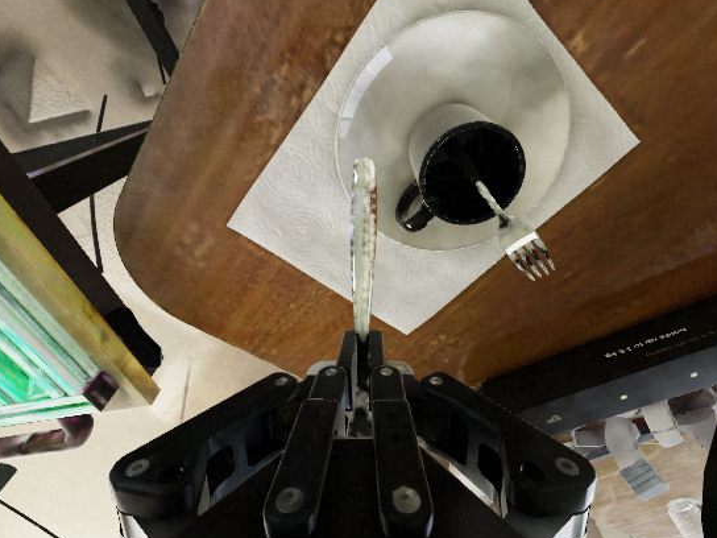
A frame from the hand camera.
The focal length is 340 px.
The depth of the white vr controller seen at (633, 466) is 512 mm.
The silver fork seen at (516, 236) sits 268 mm from the camera.
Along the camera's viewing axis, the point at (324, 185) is 375 mm out.
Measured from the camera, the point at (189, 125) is 348 mm away.
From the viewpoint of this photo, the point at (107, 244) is 1355 mm away.
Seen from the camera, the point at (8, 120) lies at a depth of 1113 mm.
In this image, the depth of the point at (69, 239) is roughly 470 mm.
